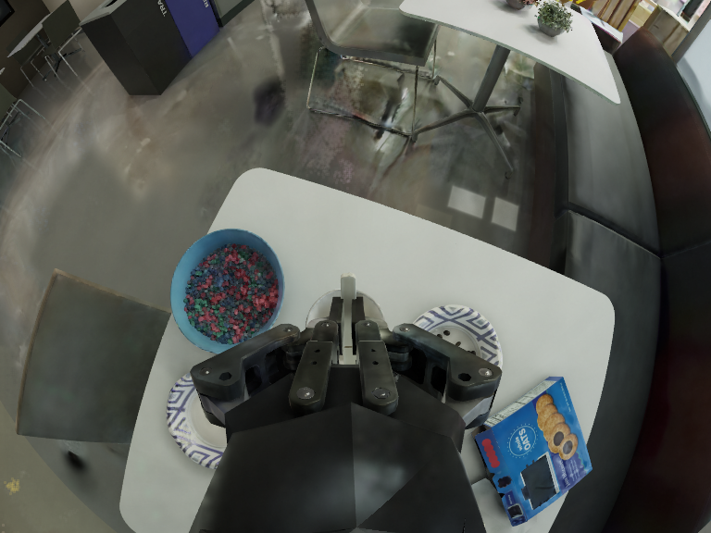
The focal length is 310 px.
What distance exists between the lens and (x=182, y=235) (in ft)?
4.250

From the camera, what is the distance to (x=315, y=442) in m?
0.055

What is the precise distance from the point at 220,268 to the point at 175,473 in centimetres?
35.9

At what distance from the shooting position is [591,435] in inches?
23.19

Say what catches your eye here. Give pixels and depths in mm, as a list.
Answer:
- chair (409, 40): 1040 mm
- green plant (555, 23): 617 mm
- blue snack box (550, 441): 345 mm

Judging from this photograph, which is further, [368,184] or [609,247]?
[368,184]

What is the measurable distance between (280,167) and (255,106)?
49.4 cm

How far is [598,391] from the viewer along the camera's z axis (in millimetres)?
400

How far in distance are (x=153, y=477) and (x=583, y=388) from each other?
76.6 centimetres

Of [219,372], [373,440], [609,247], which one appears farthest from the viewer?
[609,247]

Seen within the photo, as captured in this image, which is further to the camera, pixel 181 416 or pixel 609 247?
pixel 609 247

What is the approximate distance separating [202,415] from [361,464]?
0.465 meters

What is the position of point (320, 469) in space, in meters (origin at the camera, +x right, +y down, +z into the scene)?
(-0.006, 0.038, 0.048)

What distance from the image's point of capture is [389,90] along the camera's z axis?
153.3 centimetres

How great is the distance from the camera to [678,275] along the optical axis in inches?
24.73

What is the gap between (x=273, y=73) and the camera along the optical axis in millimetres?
1598

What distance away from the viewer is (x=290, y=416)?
92mm

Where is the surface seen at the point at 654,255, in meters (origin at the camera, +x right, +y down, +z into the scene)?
(1.083, -0.038, 0.733)
